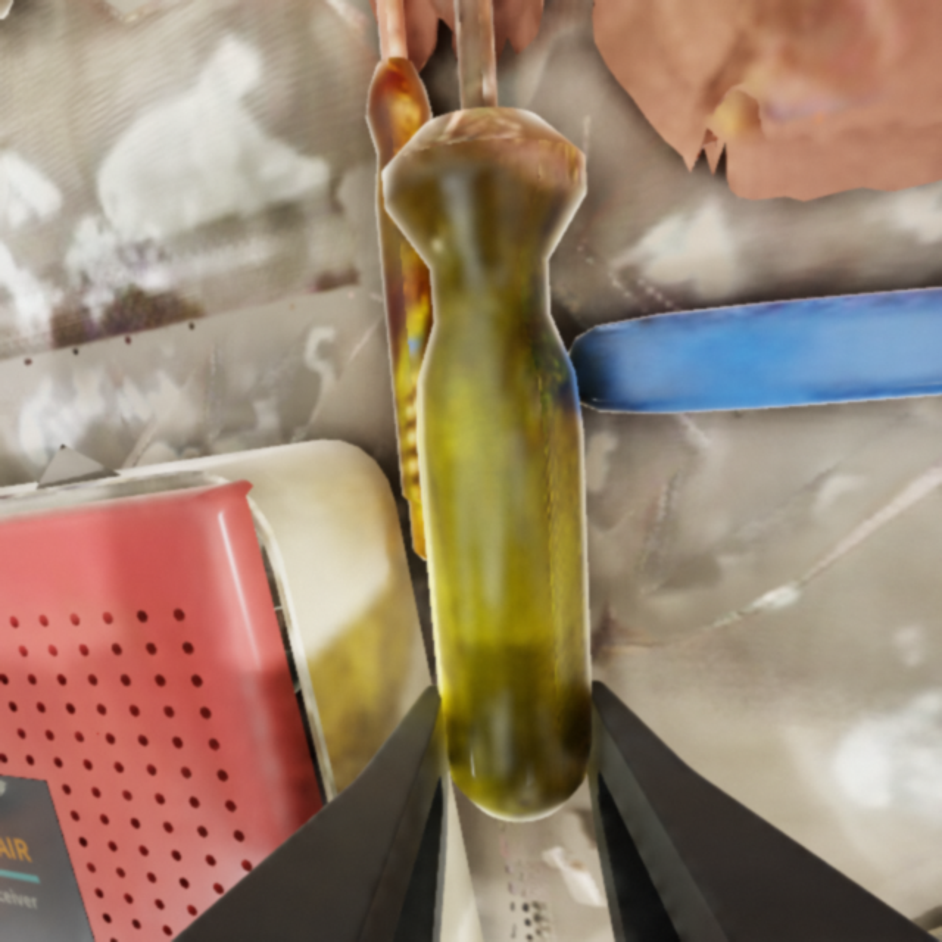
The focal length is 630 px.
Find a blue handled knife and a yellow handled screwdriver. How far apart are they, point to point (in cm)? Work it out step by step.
Blue handled knife: pixel (810, 345), depth ~ 9.0 cm
Yellow handled screwdriver: pixel (524, 190), depth ~ 7.7 cm
Offset in the image plane ~ 4.5 cm
Depth offset = 9.0 - 7.7 = 1.3 cm
Total distance = sqrt(offset in the image plane**2 + depth offset**2) = sqrt(4.5**2 + 1.3**2) = 4.7 cm
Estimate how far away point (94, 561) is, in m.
0.10
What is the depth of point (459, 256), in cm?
8.3
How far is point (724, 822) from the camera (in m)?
0.06
